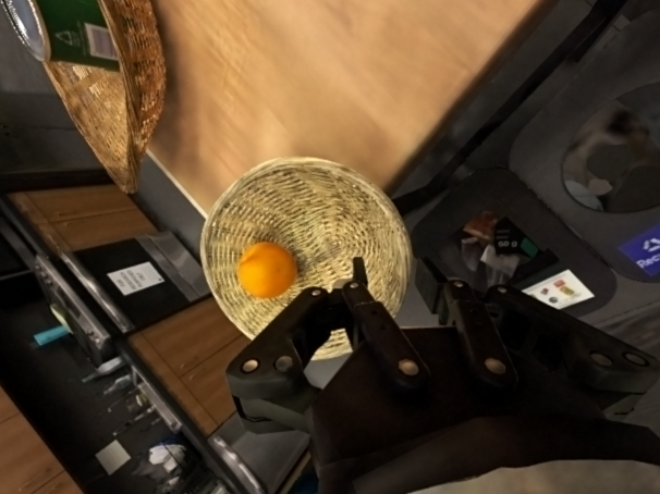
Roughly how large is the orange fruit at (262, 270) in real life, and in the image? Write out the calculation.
Physical span ≈ 5.4 cm
Edge pixels: (238, 270), (297, 270)
Apparent span = 297 - 238 = 59 px
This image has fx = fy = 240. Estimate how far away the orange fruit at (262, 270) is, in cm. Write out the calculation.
Depth = focal length · physical span / apparent span = 240 · 5.4 / 59 = 22.0 cm
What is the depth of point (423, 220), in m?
0.62
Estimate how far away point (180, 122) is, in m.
0.28
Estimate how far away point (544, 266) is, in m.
0.77
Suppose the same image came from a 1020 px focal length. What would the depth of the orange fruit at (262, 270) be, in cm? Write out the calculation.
Depth = focal length · physical span / apparent span = 1020 · 5.4 / 59 = 93.4 cm
